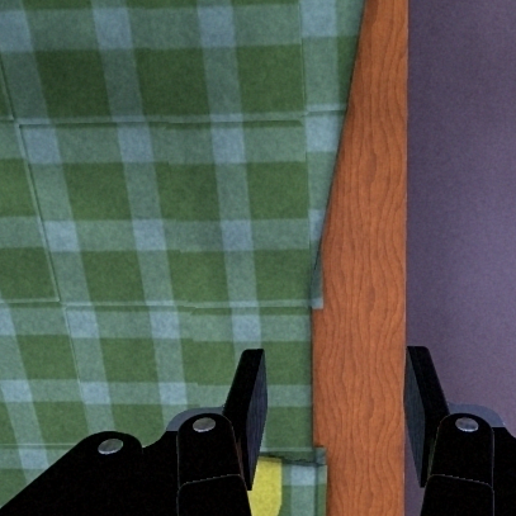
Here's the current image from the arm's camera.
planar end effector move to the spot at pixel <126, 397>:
left 4.4 in; down 2.9 in
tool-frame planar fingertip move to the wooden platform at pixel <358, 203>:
right 0.4 in; up 1.0 in
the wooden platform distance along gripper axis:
4.3 in
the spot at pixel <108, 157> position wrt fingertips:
left 3.9 in; up 1.9 in; forward 4.1 in
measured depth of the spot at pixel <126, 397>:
11.3 in
